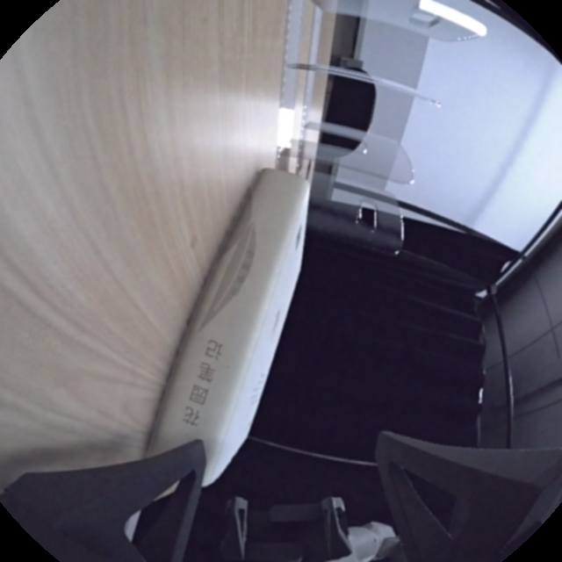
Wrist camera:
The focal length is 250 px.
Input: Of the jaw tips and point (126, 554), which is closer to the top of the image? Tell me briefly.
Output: The jaw tips are nearer the top of the image than point (126, 554).
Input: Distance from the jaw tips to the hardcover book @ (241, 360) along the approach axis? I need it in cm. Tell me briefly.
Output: About 3.6 cm.
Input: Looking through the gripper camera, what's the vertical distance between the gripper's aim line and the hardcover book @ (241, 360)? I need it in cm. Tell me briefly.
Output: 3.1 cm up in the tool frame.
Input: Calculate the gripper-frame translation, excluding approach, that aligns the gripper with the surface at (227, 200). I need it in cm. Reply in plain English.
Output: 3.5 cm to the left and 11.9 cm up to line up with the surface at (227, 200).
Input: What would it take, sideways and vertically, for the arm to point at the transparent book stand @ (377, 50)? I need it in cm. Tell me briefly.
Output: Just 10.6 cm to the right and 33.7 cm up.
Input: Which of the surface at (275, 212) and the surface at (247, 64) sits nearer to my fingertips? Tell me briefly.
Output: The surface at (275, 212) — that one's closer.
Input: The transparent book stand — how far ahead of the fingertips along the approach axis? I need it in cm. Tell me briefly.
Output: Close to 9.3 cm.
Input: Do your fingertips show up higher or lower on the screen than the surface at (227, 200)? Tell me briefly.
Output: The fingertips are lower in the image.
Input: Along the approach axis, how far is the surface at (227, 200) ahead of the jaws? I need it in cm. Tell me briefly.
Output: 5.1 cm or so.
